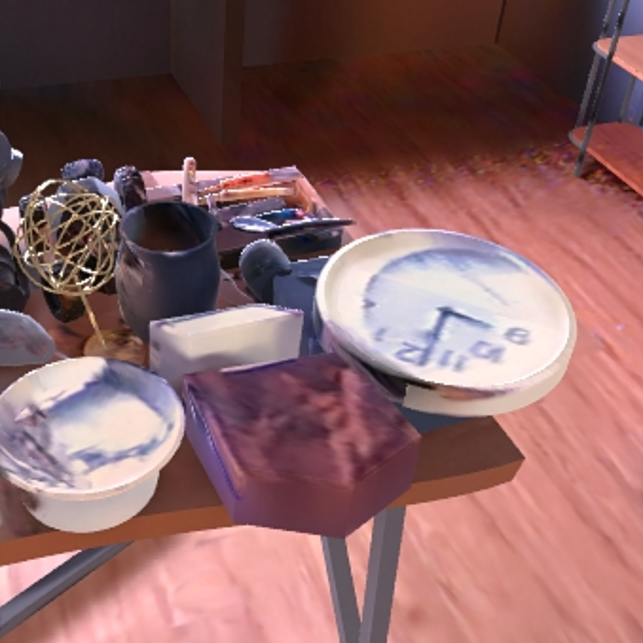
The width of the dark red box is 0.28 m.
Between the dark red box and the white wall clock near (x=433, y=308), the one closer to the camera is the dark red box.
The real width of the white pedestal bowl is about 0.23 m.
Measured from the camera, the white pedestal bowl is 1.18 m away.
